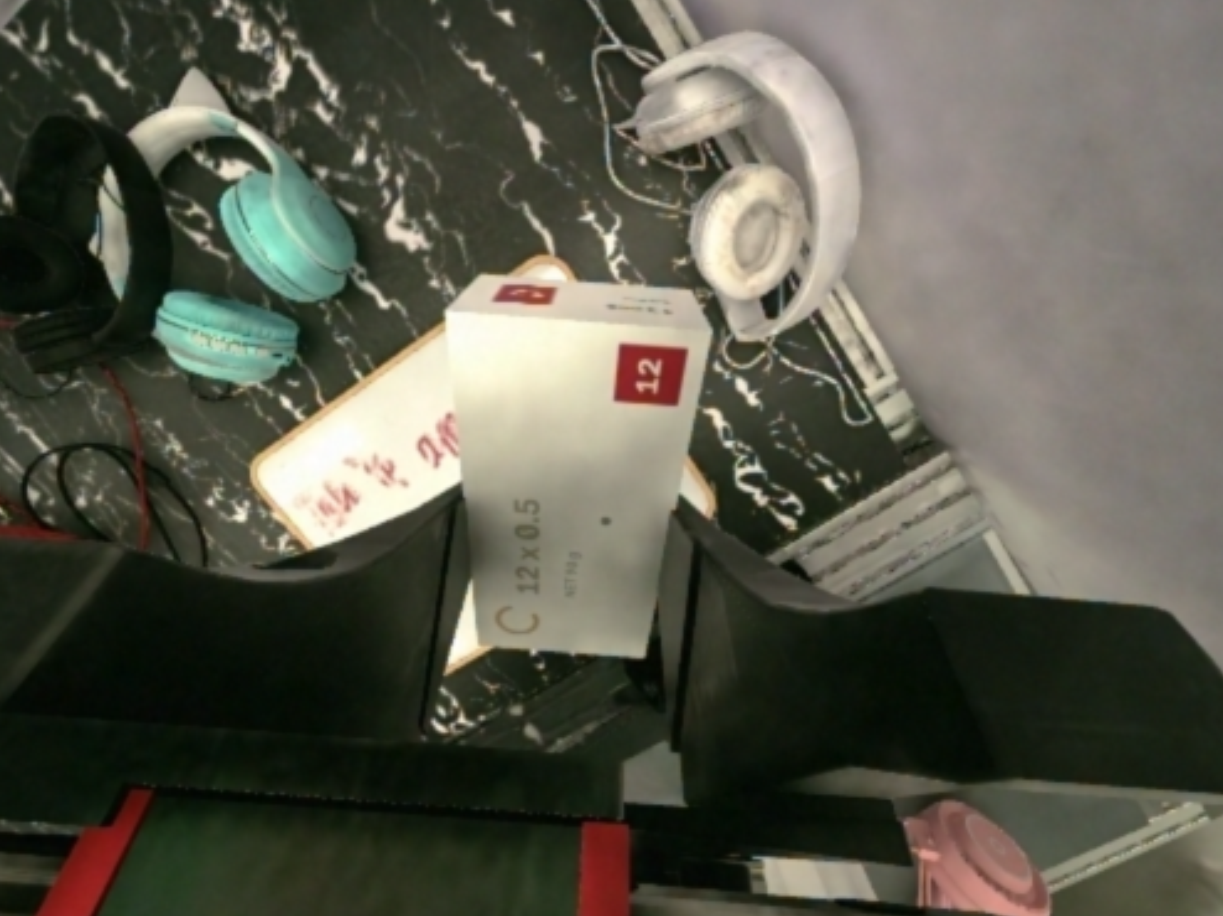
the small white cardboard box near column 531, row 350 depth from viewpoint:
0.10 meters.
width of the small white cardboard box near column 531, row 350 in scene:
0.06 meters.
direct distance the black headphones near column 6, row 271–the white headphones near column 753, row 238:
0.55 meters.
